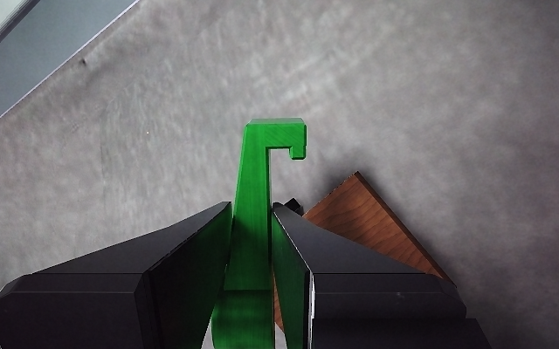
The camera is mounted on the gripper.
(1) How much distance separates the camera from the surface at column 533, row 209?
Solution: 0.177 metres
(2) is the surface at column 36, row 256 behind the surface at column 51, row 29 depth-wise
Yes or no?
Solution: No
(3) Checking: how far is the surface at column 542, row 153 from my camera right now?
Solution: 0.169 metres
(4) Roughly how far is the surface at column 349, row 10 from the surface at column 36, row 256 in the actual scene?
Solution: 0.321 metres
(5) Which lies at the greater depth: the surface at column 9, row 183 or the surface at column 349, row 10?
Solution: The surface at column 9, row 183
(6) how far apart the surface at column 542, row 153 and the surface at column 51, row 29
Solution: 1.529 metres
(7) Depth of the surface at column 122, row 219 from the viewer?
Solution: 0.301 metres
